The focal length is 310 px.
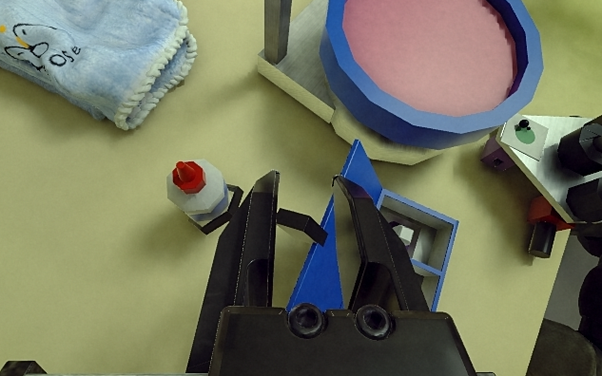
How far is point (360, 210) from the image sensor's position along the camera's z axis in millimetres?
90

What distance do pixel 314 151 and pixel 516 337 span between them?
0.22 metres

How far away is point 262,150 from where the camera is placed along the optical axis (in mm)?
269

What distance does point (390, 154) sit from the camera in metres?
0.26

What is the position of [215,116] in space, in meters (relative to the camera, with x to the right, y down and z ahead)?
(-0.075, -0.063, 0.273)

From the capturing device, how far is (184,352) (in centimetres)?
21.9

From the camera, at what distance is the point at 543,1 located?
1.175 feet

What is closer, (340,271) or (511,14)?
(340,271)

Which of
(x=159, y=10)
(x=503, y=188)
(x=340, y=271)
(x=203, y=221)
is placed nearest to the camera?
(x=340, y=271)

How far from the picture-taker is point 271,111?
280mm

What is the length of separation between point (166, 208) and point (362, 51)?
0.19m

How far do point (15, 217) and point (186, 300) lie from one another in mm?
141

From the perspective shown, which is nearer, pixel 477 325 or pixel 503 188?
pixel 477 325

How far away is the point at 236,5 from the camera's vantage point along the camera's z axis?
30.8cm

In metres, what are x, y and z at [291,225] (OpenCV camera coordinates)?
(-0.004, 0.017, 0.143)

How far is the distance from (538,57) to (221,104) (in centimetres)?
24.8

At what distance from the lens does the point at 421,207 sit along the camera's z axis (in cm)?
21.6
